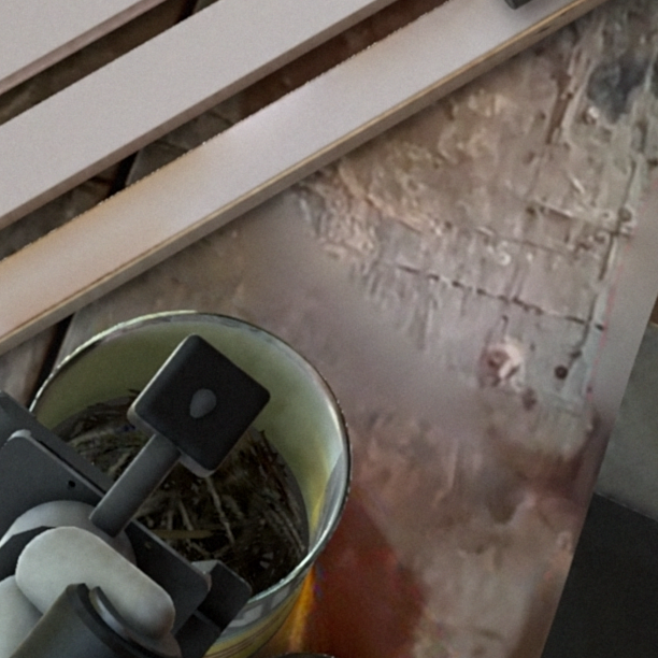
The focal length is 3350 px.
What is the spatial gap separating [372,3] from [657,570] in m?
0.57

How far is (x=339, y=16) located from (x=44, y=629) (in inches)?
25.48

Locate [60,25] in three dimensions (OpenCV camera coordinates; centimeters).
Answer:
(-14.5, -16.4, 181.3)

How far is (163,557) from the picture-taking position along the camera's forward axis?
1.35m

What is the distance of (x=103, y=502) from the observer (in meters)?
1.33

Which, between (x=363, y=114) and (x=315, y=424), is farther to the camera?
(x=363, y=114)

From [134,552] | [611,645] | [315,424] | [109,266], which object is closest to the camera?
[134,552]

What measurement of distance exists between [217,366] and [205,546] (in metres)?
0.42

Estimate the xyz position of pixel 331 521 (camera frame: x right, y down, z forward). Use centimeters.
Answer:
(0.1, 9.1, 158.4)

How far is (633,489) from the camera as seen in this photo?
226.5cm

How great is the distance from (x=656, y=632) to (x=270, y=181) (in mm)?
578

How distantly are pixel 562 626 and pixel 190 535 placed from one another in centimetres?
55.0

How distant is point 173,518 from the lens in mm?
1754

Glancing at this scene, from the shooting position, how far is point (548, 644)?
7.307ft

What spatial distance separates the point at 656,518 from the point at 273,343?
704 millimetres

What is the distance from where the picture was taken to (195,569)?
4.455 feet

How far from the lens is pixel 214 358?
1337mm

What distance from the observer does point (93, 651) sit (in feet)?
4.05

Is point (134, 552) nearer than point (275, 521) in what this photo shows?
Yes

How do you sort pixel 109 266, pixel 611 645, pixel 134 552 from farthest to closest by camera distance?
1. pixel 611 645
2. pixel 109 266
3. pixel 134 552

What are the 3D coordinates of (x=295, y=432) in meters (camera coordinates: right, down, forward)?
(-0.017, 0.053, 1.718)

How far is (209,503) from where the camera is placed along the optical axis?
5.735 feet

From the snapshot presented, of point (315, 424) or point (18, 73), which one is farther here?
point (18, 73)
